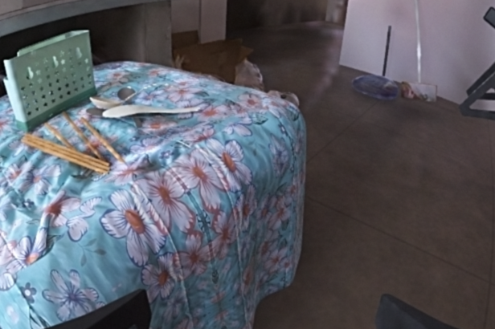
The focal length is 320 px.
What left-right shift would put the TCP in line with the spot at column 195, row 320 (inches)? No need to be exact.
left 5
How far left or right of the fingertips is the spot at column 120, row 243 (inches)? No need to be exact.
left 6
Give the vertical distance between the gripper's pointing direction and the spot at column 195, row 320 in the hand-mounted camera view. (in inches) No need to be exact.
down 11
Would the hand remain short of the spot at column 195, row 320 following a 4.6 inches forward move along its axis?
Yes
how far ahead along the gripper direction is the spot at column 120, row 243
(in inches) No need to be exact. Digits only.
7
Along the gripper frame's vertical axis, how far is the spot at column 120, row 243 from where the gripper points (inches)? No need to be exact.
down 3
